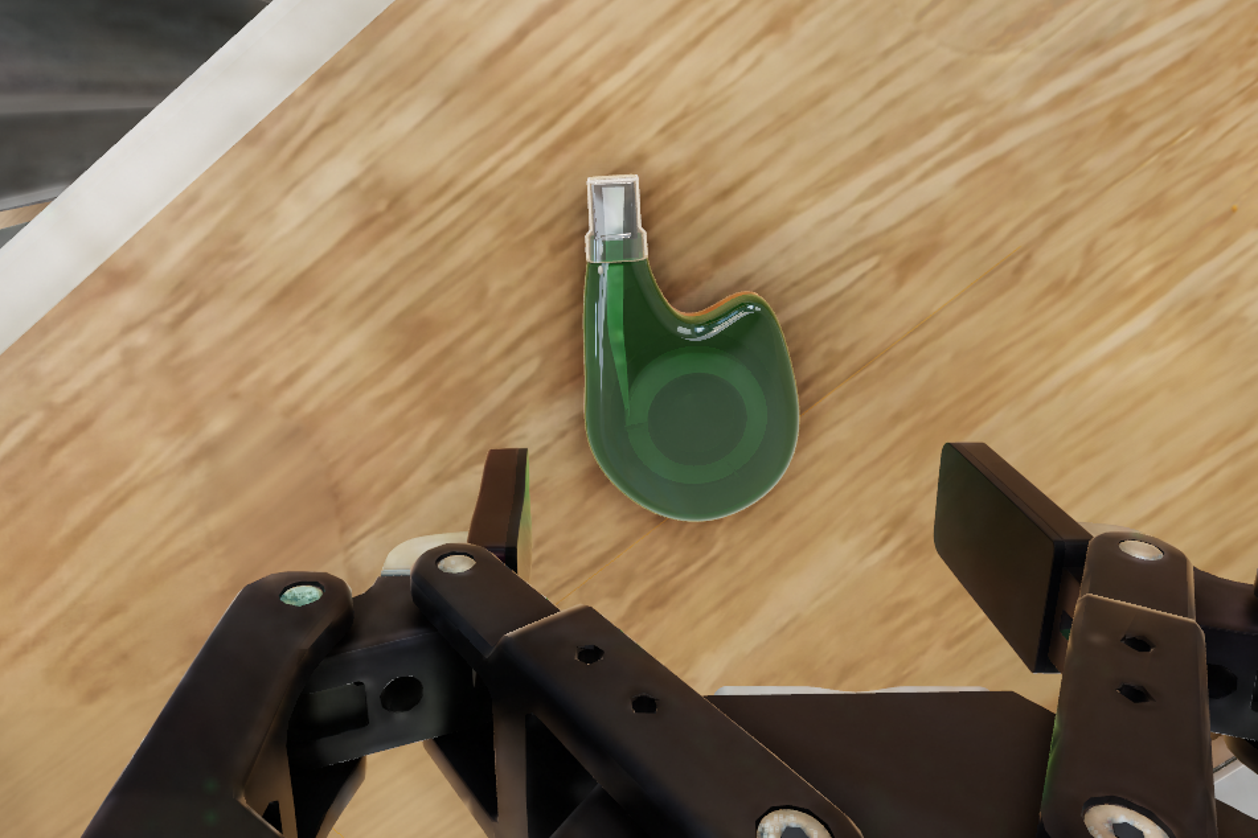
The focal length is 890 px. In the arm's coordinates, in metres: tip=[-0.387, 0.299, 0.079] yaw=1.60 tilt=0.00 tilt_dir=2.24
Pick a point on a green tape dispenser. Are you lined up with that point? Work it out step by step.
Green tape dispenser: pixel (683, 414)
Where the gripper would land: (695, 407)
Error right in the image ≈ -0.003 m
Error up in the image ≈ -0.002 m
Image right, in the arm's axes = (cos(yaw), sin(yaw)) = (cos(1.60), sin(1.60)) = (-0.029, 1.000)
Image up, in the arm's axes = (-sin(yaw), cos(yaw)) = (-1.000, -0.029)
Move = error right × image right + error up × image up = -0.003 × (-0.029, 1.000) + (-0.002) × (-1.000, -0.029) = (0.002, -0.003) m
Goal = tip + move = (-0.387, 0.299) + (0.002, -0.003) = (-0.385, 0.296) m
Length of the move = √(0.002² + (-0.003)²) = 0.004 m
Lined up (within 0.02 m)? 0.004 < 0.02, so yes
